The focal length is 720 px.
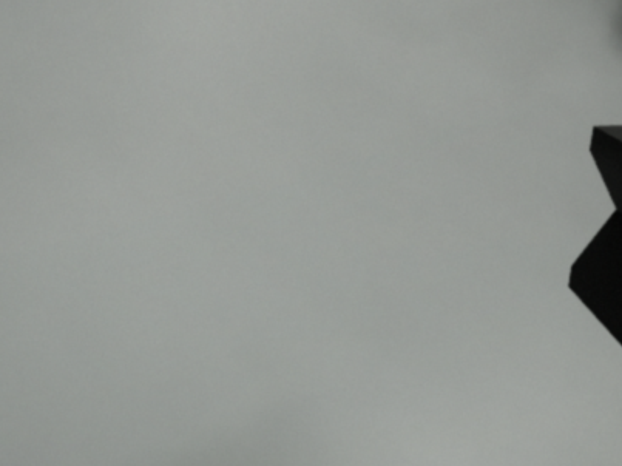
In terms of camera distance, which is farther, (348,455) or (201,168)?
(201,168)

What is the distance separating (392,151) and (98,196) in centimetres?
9.6

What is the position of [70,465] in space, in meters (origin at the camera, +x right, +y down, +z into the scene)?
(-0.065, 0.063, 0.192)

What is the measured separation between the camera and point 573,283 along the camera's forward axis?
9.6 cm

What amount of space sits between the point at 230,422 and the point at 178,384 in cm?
1.8

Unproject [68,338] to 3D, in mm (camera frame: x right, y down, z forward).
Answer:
(-71, 31, 206)

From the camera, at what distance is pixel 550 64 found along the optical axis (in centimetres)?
25.7

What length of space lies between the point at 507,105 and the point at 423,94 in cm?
2.8

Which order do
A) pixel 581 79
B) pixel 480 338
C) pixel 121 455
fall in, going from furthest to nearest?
pixel 581 79 > pixel 480 338 > pixel 121 455

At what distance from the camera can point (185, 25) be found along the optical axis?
25.5cm

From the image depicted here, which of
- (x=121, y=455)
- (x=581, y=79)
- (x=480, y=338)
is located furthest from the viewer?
(x=581, y=79)

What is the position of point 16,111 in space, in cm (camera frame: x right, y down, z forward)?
(-9.9, -4.1, 23.7)

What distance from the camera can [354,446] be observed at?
7.85 inches

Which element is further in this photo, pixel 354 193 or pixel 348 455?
pixel 354 193

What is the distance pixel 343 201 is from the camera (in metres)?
0.230

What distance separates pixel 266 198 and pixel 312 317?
42 millimetres

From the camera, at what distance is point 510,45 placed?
25.9cm

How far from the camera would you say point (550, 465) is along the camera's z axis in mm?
201

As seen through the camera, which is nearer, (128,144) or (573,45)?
(128,144)

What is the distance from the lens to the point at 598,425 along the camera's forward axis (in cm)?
20.6

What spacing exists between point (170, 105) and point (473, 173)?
0.102 m

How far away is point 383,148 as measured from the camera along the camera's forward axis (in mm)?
239

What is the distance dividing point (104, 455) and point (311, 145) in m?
0.115
